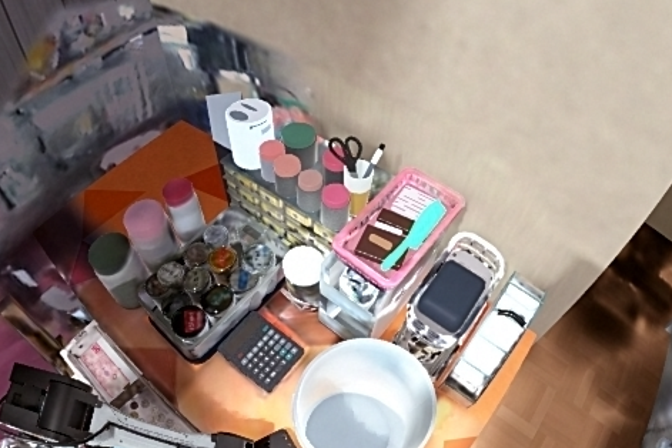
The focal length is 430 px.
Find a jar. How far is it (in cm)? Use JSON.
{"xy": [151, 219], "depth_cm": 83.9}
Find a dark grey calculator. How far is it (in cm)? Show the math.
Pixel: (276, 355)
Opposite edges: (234, 329), (288, 372)
Size in the image = √((288 − 234)² + (372 − 329)²) = 69 px
Real size ≈ 14.3 cm
Depth = focal length × real size / size in the image = 430 × 14.3 / 69 = 89.1 cm
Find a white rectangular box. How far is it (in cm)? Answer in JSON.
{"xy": [482, 354], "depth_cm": 70.9}
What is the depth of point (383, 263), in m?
0.676
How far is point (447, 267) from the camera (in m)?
0.739
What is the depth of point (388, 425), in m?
0.745
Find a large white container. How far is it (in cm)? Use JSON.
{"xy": [390, 420], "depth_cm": 73.9}
